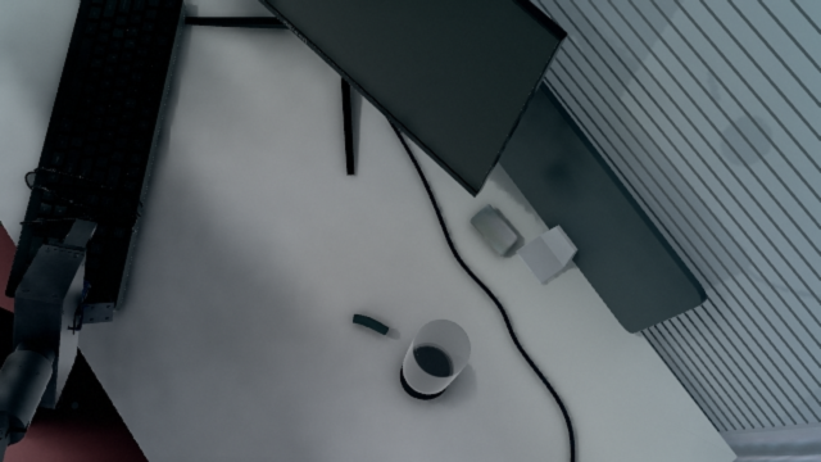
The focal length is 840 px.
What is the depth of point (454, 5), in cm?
76.1
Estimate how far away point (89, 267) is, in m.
1.04
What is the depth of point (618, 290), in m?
1.03
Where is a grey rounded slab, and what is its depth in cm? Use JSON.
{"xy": [482, 223], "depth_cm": 110.9}
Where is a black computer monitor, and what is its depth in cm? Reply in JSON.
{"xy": [408, 66], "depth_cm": 90.8}
